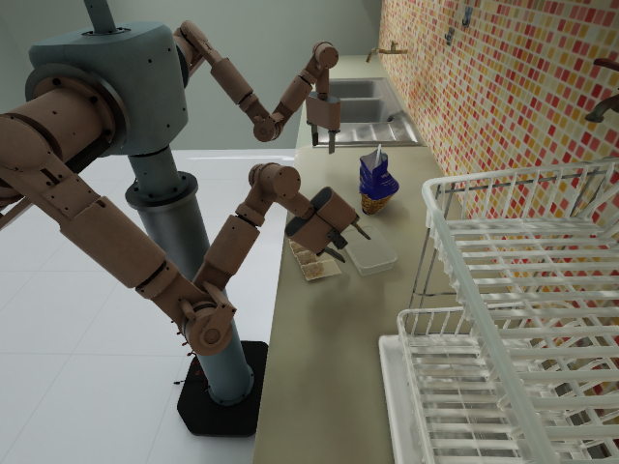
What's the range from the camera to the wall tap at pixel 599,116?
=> 479mm.
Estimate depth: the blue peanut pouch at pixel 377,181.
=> 1050mm.
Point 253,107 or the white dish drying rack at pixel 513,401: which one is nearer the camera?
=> The white dish drying rack at pixel 513,401.
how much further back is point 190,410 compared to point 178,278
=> 945mm.
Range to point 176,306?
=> 531mm.
